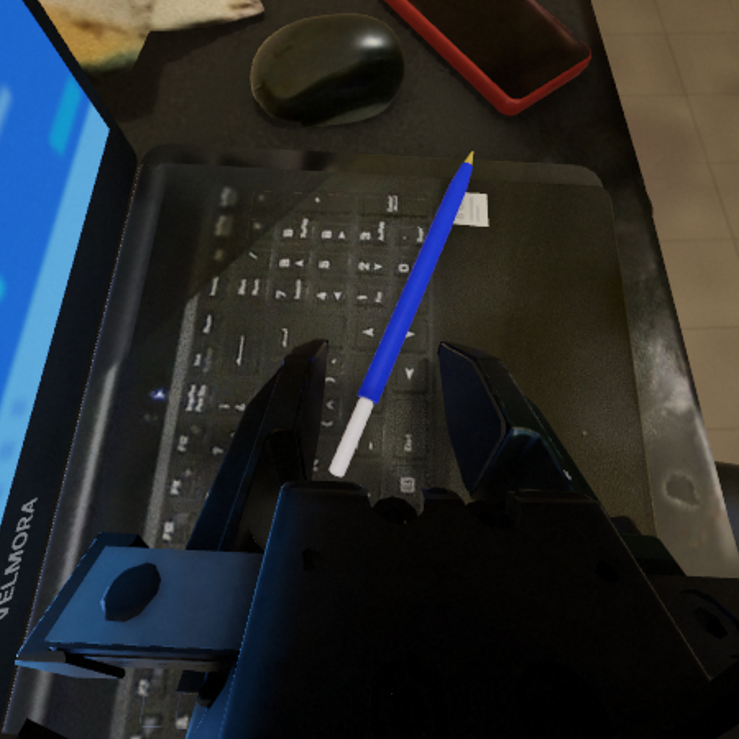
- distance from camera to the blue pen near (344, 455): 10.7 cm
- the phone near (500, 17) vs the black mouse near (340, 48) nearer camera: The black mouse
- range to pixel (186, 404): 11.6 cm
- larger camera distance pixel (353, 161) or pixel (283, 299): Pixel (353, 161)
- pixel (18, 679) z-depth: 8.5 cm
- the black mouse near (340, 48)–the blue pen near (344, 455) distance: 22.9 cm
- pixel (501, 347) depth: 13.0 cm
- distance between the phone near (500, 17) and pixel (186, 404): 31.7 cm
